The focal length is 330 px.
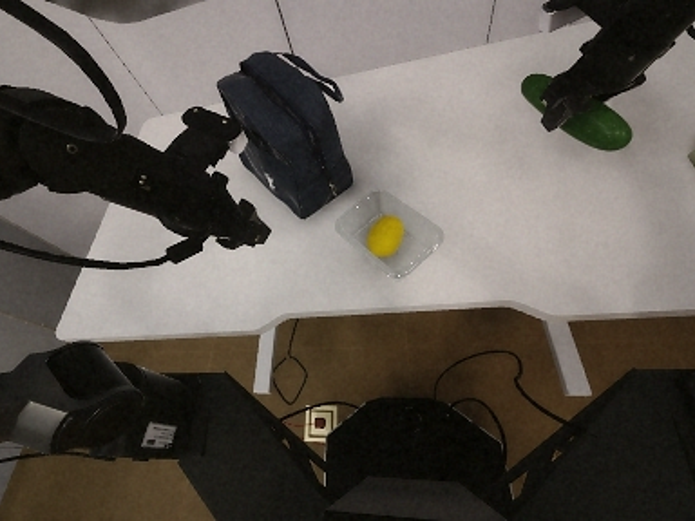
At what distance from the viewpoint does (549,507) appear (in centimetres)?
37.5

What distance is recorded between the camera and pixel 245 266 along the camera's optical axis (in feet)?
1.803

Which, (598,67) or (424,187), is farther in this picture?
(424,187)

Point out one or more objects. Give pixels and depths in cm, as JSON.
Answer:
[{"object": "yellow lemon", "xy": [390, 225], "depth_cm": 48.4}, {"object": "green cucumber", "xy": [587, 127], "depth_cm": 44.1}, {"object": "clear lunch box", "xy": [409, 255], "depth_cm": 50.7}, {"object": "dark blue lunch bag", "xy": [304, 149], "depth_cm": 46.5}]

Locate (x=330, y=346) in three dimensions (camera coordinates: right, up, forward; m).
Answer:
(-0.074, -0.319, 1.210)

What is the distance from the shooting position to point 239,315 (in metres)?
0.506

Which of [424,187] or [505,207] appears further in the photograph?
[424,187]

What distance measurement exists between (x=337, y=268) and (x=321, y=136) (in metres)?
0.198

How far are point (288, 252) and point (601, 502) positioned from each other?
1.572ft

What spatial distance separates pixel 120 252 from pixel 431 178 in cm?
61.1

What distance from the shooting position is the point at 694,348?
1.058 m

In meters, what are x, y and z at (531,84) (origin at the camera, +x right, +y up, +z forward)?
(0.256, 0.251, 0.494)

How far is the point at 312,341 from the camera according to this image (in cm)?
123.0

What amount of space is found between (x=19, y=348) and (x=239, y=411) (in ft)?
4.297

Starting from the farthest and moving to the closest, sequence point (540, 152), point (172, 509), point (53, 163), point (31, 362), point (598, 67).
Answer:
1. point (172, 509)
2. point (540, 152)
3. point (598, 67)
4. point (31, 362)
5. point (53, 163)

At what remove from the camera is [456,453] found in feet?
2.700

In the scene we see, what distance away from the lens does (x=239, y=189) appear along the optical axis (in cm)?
64.2

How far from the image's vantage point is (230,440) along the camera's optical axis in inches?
15.96
